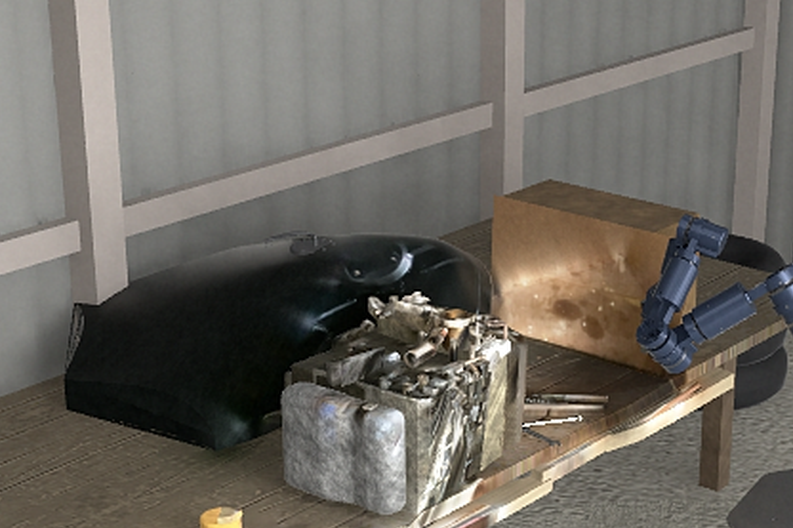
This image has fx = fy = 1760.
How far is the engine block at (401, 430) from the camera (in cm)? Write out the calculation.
Actual span: about 49.1 cm
Opposite edges: (396, 510), (410, 295)
Apparent span = sqrt((410 - 396)^2 + (510 - 295)^2) = 215 px
Depth = focal length * actual span / apparent span = 1760 * 49.1 / 215 = 401.9 cm
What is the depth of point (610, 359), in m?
4.613
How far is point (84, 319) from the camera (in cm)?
440.2
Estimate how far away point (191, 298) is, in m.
4.338
